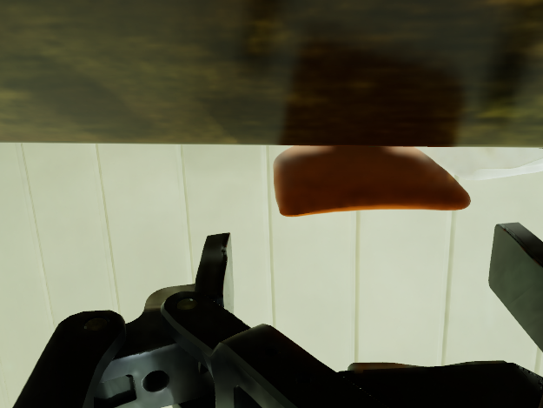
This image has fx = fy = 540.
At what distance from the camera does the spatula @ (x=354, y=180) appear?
0.154 m
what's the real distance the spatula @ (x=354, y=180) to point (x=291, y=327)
0.417 m
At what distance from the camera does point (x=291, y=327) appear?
0.550 m
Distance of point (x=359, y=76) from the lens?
0.139 m
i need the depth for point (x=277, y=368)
0.088 m
